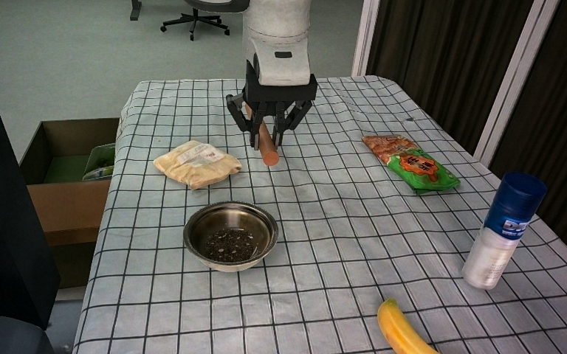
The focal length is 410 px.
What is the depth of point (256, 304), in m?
0.528
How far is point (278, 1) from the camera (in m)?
0.474
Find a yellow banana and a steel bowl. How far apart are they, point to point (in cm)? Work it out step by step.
Yellow banana: at (395, 336), depth ≈ 47.4 cm
Steel bowl: at (264, 232), depth ≈ 60.6 cm
Gap across the image ≈ 18.8 cm
Depth gap = 60.6 - 47.4 = 13.2 cm
Distance = √(gap across the image² + depth gap²) = √(18.8² + 13.2²) = 23.0 cm
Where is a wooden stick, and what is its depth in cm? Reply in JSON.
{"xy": [271, 159], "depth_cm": 64.1}
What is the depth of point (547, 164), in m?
0.750
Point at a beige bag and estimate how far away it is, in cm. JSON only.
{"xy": [204, 170], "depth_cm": 72.0}
